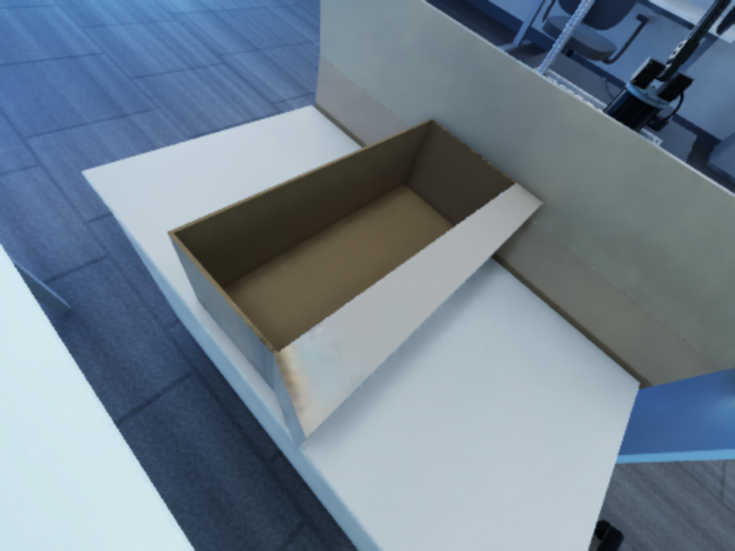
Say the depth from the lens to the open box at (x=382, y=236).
21.6 in

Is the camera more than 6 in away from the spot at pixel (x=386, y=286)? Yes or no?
Yes

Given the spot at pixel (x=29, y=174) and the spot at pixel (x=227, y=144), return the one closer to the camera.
The spot at pixel (x=227, y=144)

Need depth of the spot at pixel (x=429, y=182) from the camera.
23.3 in

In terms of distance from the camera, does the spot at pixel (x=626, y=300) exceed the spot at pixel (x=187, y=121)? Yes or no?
No

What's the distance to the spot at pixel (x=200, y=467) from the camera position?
30.9 in

